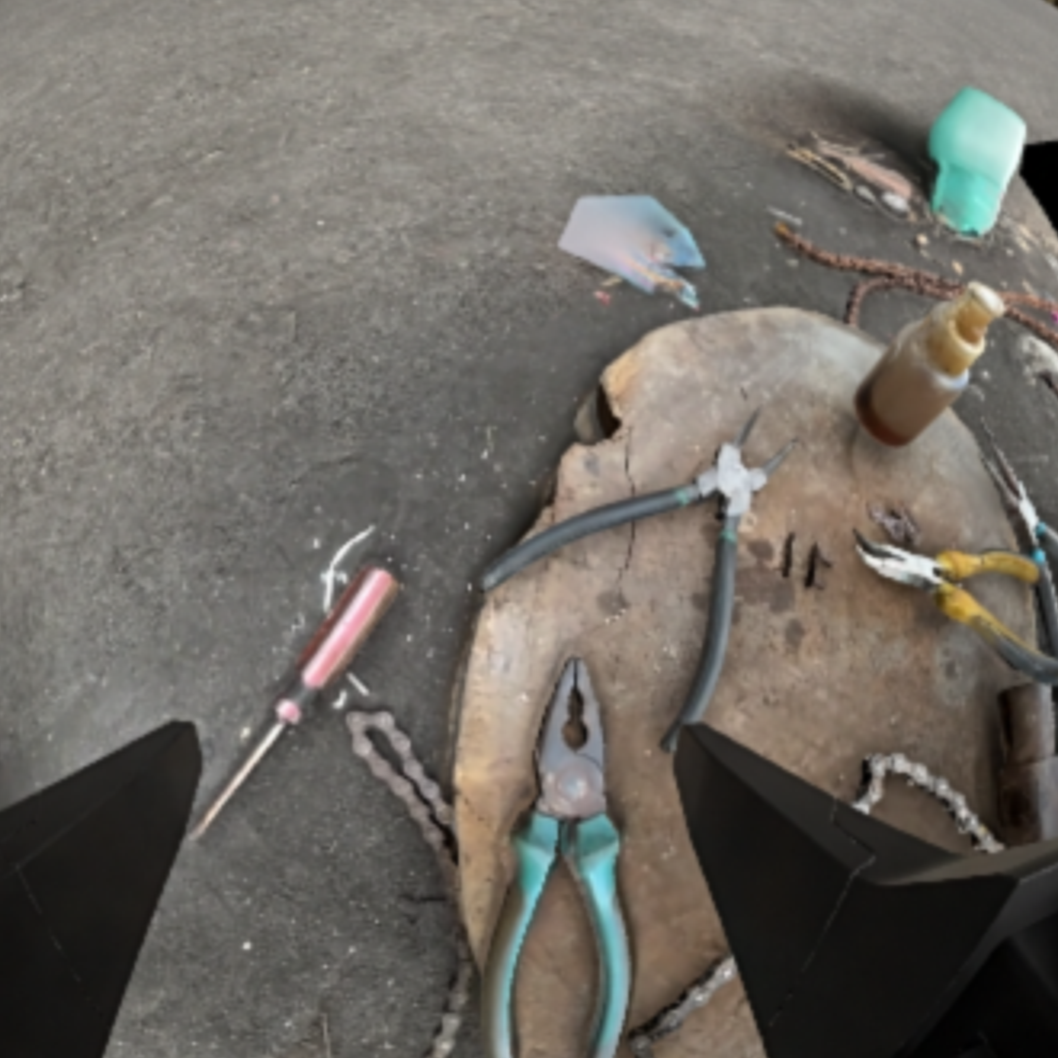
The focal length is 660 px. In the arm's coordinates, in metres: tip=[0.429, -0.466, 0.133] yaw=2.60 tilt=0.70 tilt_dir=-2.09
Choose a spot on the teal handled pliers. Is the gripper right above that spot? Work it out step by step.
Teal handled pliers: at (559, 767)
Spot straight below the gripper: (452, 779)
Gap right in the image ≈ 0.038 m
Gap up in the image ≈ 0.002 m
Image right, in the arm's axes = (cos(yaw), sin(yaw)) = (cos(2.60), sin(2.60)) = (-0.857, 0.516)
Image up, in the arm's axes = (-sin(yaw), cos(yaw)) = (-0.516, -0.857)
Move = gap right * image right + gap up * image up = 0.038 * (-0.857, 0.516) + 0.002 * (-0.516, -0.857) = (-0.034, 0.018) m
New position = tip + move = (0.429, -0.466) + (-0.034, 0.018) = (0.395, -0.448) m
Distance to move = sqrt((-0.034)^2 + 0.018^2) = 0.038 m
Lined up (within 0.02 m)? 0.038 >= 0.02, so no
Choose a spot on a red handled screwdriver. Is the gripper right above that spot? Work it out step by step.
Red handled screwdriver: at (344, 623)
Spot straight below the gripper: (452, 779)
Gap right in the image ≈ -0.047 m
Gap up in the image ≈ 0.066 m
Image right, in the arm's axes = (cos(yaw), sin(yaw)) = (cos(2.60), sin(2.60)) = (-0.857, 0.516)
Image up, in the arm's axes = (-sin(yaw), cos(yaw)) = (-0.516, -0.857)
Move = gap right * image right + gap up * image up = -0.047 * (-0.857, 0.516) + 0.066 * (-0.516, -0.857) = (0.006, -0.081) m
New position = tip + move = (0.429, -0.466) + (0.006, -0.081) = (0.435, -0.547) m
Distance to move = sqrt(0.006^2 + (-0.081)^2) = 0.081 m
Lined up (within 0.02 m)? 0.081 >= 0.02, so no
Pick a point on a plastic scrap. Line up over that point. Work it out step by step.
Plastic scrap: at (610, 232)
Spot straight below the gripper: (452, 779)
Gap right in the image ≈ 0.105 m
Gap up in the image ≈ 0.328 m
Image right, in the arm's axes = (cos(yaw), sin(yaw)) = (cos(2.60), sin(2.60)) = (-0.857, 0.516)
Image up, in the arm's axes = (-sin(yaw), cos(yaw)) = (-0.516, -0.857)
Move = gap right * image right + gap up * image up = 0.105 * (-0.857, 0.516) + 0.328 * (-0.516, -0.857) = (-0.259, -0.227) m
New position = tip + move = (0.429, -0.466) + (-0.259, -0.227) = (0.170, -0.693) m
Distance to move = sqrt((-0.259)^2 + (-0.227)^2) = 0.344 m
Lined up already (within 0.02 m)? 0.344 >= 0.02, so no
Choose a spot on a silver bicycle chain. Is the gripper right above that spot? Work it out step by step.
Silver bicycle chain: at (444, 1046)
Spot straight below the gripper: (452, 779)
Gap right in the image ≈ -0.004 m
Gap up in the image ≈ -0.121 m
Image right, in the arm's axes = (cos(yaw), sin(yaw)) = (cos(2.60), sin(2.60)) = (-0.857, 0.516)
Image up, in the arm's axes = (-sin(yaw), cos(yaw)) = (-0.516, -0.857)
Move = gap right * image right + gap up * image up = -0.004 * (-0.857, 0.516) + (-0.121) * (-0.516, -0.857) = (0.066, 0.102) m
New position = tip + move = (0.429, -0.466) + (0.066, 0.102) = (0.495, -0.364) m
Distance to move = sqrt(0.066^2 + 0.102^2) = 0.121 m
Lined up (within 0.02 m)? 0.121 >= 0.02, so no
